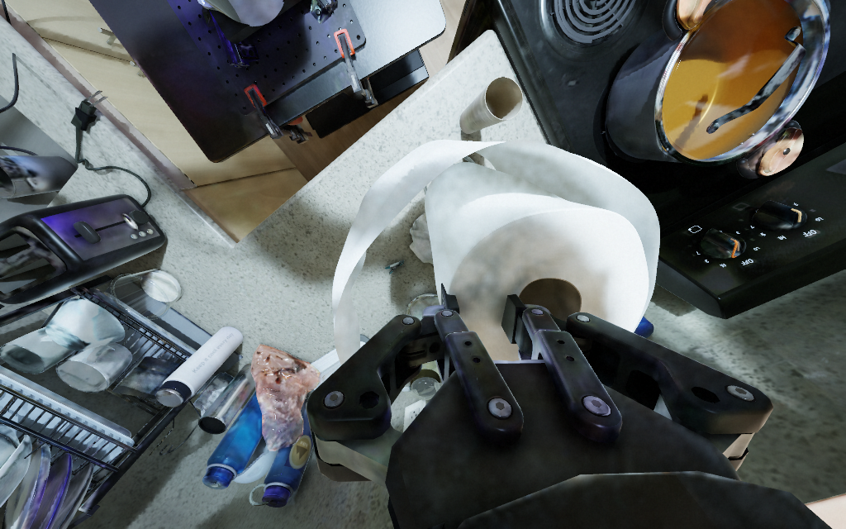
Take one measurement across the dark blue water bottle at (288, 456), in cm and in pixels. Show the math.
Real size: about 9.5 cm
Opposite edges: (277, 450), (305, 466)
Apparent size = sqrt((305 - 277)^2 + (466 - 450)^2) = 32 px
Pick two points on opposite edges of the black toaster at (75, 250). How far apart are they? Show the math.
Real size: about 15.0 cm
Opposite edges: (58, 205), (86, 279)
Apparent size = sqrt((86 - 58)^2 + (279 - 205)^2) = 79 px
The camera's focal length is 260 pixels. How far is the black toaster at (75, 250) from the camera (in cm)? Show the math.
Distance from the camera = focal length * real size / apparent size = 260 * 15.0 / 79 = 49.4 cm
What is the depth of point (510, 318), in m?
0.139
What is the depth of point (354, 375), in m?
0.085
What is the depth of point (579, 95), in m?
0.513
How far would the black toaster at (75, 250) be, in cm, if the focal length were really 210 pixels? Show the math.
Distance from the camera = focal length * real size / apparent size = 210 * 15.0 / 79 = 39.9 cm
